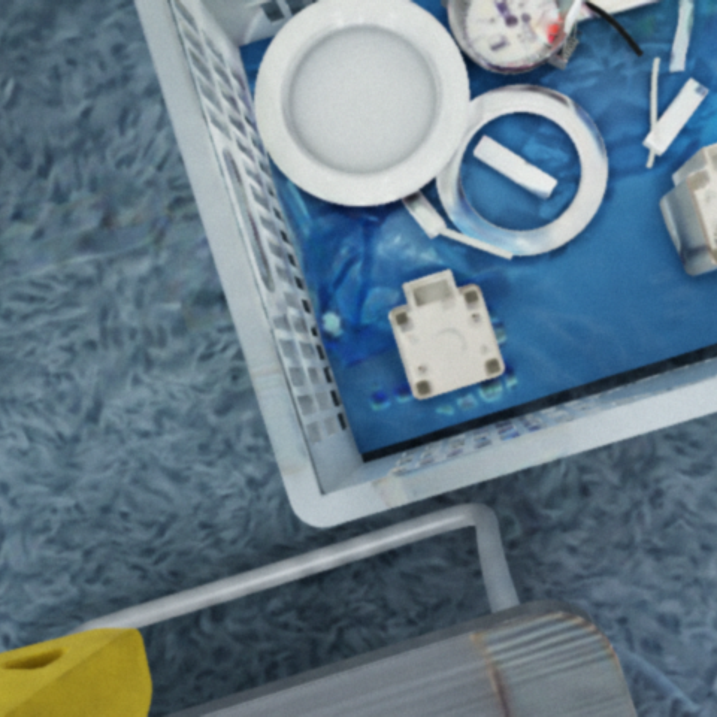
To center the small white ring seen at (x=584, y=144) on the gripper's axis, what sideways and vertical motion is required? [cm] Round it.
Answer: right: 9 centimeters, up: 6 centimeters
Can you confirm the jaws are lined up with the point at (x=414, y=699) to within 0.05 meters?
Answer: nope
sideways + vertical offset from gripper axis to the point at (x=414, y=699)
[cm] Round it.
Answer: left: 1 centimeter, down: 12 centimeters
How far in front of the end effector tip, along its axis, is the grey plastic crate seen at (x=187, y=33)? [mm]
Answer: 334 millimeters
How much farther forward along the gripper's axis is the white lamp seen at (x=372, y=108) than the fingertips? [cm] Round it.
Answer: 40 centimeters
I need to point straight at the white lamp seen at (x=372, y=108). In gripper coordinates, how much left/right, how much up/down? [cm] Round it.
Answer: left: 6 centimeters, up: 9 centimeters
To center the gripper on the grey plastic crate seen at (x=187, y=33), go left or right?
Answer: left
